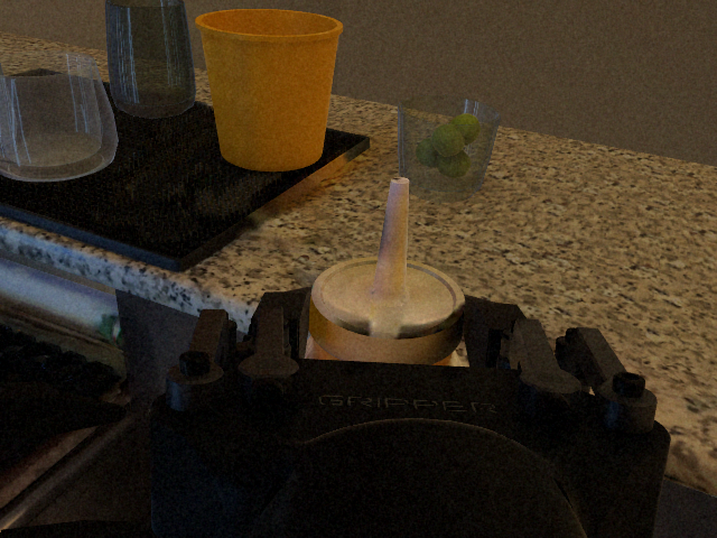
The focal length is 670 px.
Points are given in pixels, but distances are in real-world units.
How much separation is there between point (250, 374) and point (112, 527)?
149 millimetres

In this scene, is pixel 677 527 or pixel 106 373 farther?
pixel 106 373

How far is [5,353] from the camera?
75.9 cm

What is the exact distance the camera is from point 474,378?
0.454ft

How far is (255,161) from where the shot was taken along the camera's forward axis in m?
0.572

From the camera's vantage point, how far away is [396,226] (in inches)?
8.04

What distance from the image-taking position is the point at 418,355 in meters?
0.203

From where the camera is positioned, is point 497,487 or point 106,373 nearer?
point 497,487

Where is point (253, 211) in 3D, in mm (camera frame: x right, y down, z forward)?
(-81, -45, 521)

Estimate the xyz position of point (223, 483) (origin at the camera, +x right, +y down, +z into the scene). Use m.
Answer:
(-0.021, 0.034, 0.106)

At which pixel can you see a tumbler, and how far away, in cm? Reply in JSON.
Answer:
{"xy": [165, 73], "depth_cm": 66.1}

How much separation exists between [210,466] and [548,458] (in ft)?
0.176

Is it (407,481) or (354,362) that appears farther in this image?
(354,362)

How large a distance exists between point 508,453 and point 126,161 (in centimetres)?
55.7

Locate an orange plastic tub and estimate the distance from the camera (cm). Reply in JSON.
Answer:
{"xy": [290, 68], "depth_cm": 52.8}

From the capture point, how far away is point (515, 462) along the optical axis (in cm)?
8.7

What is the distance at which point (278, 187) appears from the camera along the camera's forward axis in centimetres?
57.2

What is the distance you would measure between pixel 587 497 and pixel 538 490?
0.026 meters

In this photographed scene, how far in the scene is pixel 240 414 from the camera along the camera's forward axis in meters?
0.118
